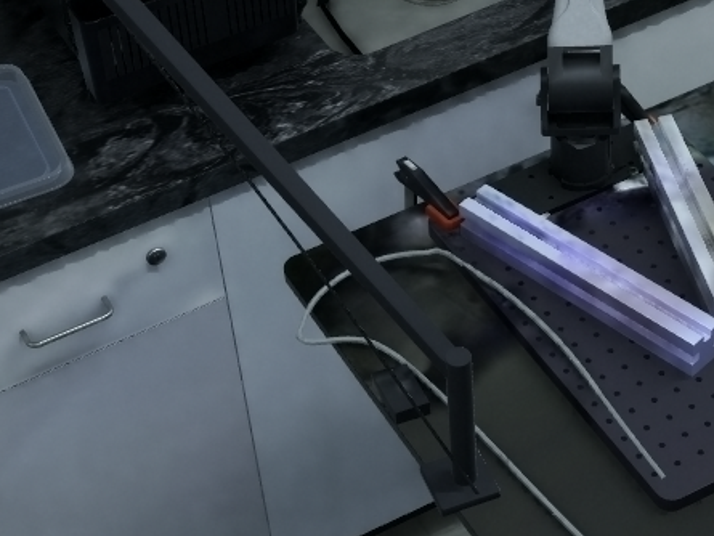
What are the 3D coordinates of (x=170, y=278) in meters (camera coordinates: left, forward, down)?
(0.217, 2.272, 0.012)

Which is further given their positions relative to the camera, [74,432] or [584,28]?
[74,432]

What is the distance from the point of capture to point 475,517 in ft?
5.962

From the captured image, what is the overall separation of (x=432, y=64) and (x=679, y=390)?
22.76 inches

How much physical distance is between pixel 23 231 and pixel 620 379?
2.234ft

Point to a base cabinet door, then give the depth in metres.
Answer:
[52, 522], 2.430 metres

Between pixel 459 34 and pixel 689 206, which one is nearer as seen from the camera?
pixel 689 206

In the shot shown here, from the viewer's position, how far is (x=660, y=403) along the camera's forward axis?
6.157 feet

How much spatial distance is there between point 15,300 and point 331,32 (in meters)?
0.643

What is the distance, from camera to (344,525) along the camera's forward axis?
2721 millimetres

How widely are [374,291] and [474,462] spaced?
21.0 centimetres

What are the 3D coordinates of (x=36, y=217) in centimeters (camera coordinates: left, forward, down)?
(35.5, 215.2, -5.6)

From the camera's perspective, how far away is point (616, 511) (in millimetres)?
1810

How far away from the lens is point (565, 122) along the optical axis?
2060 mm

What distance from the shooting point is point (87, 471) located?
2.404m

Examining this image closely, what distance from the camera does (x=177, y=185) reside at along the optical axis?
2173 millimetres

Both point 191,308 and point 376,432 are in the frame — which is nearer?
point 191,308

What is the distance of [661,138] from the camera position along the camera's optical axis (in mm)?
2094
